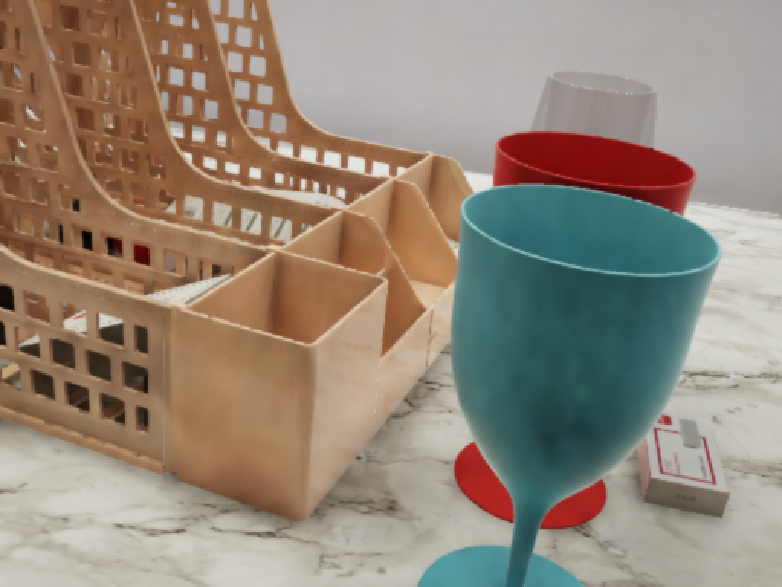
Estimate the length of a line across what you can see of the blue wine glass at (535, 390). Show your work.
Physical span ≈ 6.9 cm
Endpoints: (453, 381), (667, 406)
Apparent span = sqrt((667 - 453)^2 + (406 - 381)^2) = 215 px
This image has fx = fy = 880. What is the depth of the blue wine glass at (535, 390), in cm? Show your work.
Depth = focal length * physical span / apparent span = 880 * 6.9 / 215 = 28.2 cm
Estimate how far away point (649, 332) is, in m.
0.260
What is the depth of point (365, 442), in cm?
44.9
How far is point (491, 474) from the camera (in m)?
0.431
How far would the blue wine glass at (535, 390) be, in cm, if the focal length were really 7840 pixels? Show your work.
Depth = focal length * physical span / apparent span = 7840 * 6.9 / 215 = 251.6 cm
